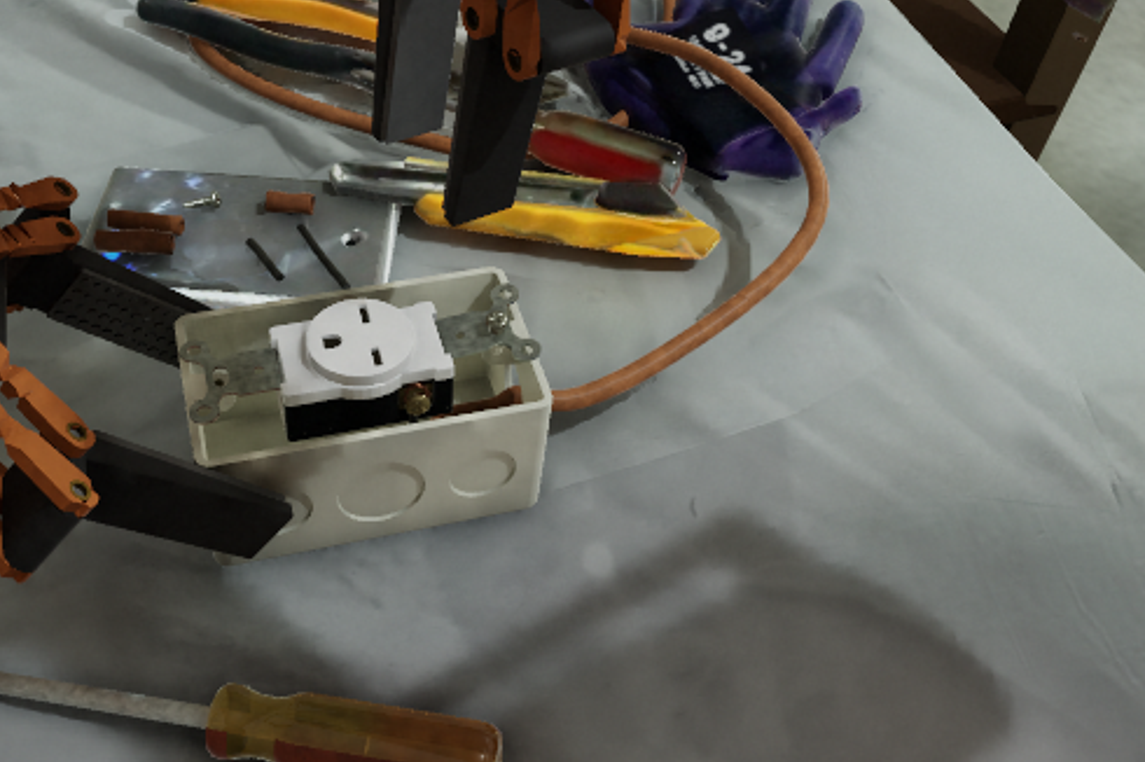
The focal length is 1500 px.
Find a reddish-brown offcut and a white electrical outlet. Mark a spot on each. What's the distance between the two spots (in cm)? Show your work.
Reddish-brown offcut: pixel (127, 239), depth ≈ 53.4 cm
White electrical outlet: pixel (339, 372), depth ≈ 42.8 cm
Gap across the image ≈ 9.4 cm
Depth gap = 53.4 - 42.8 = 10.6 cm
Distance = sqrt(gap across the image^2 + depth gap^2) = sqrt(9.4^2 + 10.6^2) = 14.2 cm
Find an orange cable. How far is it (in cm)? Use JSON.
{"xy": [690, 337], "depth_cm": 48.5}
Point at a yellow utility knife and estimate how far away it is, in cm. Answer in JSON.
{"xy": [547, 206], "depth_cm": 55.3}
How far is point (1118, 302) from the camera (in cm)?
54.5
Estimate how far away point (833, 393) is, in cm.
50.6
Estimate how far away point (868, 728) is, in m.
0.41
